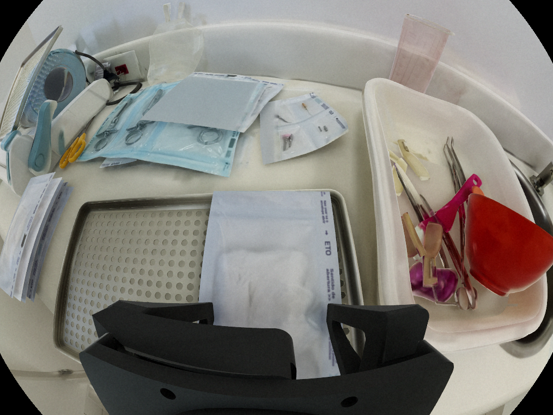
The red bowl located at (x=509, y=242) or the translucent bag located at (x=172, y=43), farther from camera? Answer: the translucent bag
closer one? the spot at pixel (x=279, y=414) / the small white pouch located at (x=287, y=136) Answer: the spot at pixel (x=279, y=414)
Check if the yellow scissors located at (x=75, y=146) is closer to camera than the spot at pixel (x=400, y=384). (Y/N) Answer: N
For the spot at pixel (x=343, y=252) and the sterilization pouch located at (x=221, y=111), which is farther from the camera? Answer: the sterilization pouch located at (x=221, y=111)
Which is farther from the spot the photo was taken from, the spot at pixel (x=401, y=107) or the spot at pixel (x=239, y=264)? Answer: the spot at pixel (x=401, y=107)
